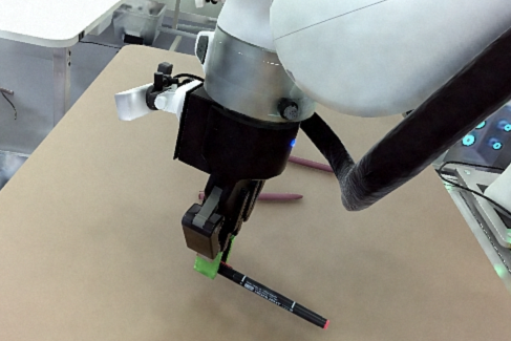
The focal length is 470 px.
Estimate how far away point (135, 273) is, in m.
0.470
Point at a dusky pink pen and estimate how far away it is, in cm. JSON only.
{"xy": [291, 197], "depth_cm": 61.7}
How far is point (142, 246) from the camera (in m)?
0.504
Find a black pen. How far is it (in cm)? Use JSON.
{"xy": [265, 291], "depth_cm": 43.4}
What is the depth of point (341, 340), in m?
0.440
